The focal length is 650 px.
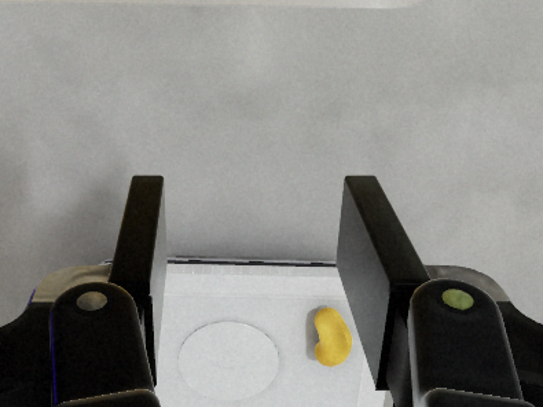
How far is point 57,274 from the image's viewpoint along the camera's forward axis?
0.103 meters

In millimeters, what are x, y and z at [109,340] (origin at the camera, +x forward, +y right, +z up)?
(82, -21, -17)

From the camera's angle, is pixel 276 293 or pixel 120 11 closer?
pixel 120 11

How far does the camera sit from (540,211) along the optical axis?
0.337 m

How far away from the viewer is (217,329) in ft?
1.047

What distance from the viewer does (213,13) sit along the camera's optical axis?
0.914 feet

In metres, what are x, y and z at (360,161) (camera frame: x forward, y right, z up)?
(0.317, 0.043, 0.020)

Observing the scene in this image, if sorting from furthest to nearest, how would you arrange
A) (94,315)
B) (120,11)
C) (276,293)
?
(276,293) > (120,11) > (94,315)

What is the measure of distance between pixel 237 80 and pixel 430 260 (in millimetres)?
140

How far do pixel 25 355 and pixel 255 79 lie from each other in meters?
0.223

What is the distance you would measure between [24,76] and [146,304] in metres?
0.222

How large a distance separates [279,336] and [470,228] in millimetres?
110

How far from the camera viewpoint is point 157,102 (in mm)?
296

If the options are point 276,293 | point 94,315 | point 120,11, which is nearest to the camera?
point 94,315

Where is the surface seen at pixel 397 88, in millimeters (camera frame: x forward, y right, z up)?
(301, 58, 53)

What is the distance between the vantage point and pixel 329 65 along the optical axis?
0.293m

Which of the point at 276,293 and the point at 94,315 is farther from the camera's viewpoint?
the point at 276,293

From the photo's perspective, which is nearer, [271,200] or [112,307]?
[112,307]

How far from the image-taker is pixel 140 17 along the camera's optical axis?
277mm

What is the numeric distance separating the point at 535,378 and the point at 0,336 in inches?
2.85

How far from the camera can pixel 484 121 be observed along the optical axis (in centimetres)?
31.2

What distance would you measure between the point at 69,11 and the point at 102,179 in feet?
0.270

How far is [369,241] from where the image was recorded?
113mm
